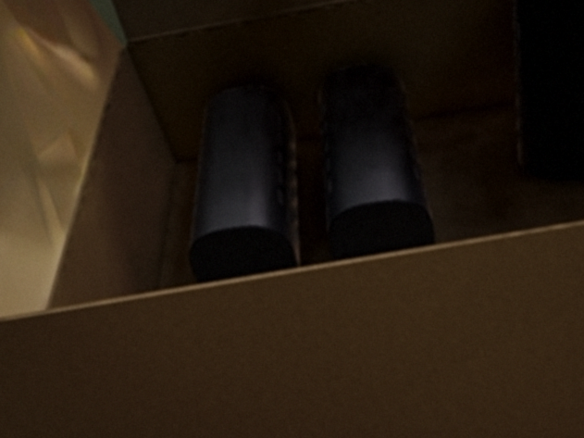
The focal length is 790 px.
Input: What's the camera depth reading for the boxed speaker at column 550, row 110? I need it in m.
Output: ~0.680 metres.
Input: Measure point column 543, row 159 to point column 18, row 391, straight line. I need it in m.
Output: ~0.498 metres.
Input: how far away is point column 196, row 194 from the camera in this shot
I need it in m.
Output: ~0.711 metres.
Input: Measure the boxed speaker at column 550, row 110 to point column 25, row 191, straight line. I need it in m.
Output: ~0.436 metres.
Input: In this picture, how far from the camera is point column 25, row 191? I need it in m.
Output: ~0.564 metres.
Input: How far away does point column 364, row 54 sit from the point where this was shot? I need it in m.
Output: ~0.793 metres.
Input: Tell me how far into the scene point column 18, row 391 sits, measured from the camera. I need it in m.
Output: ~0.441 metres.
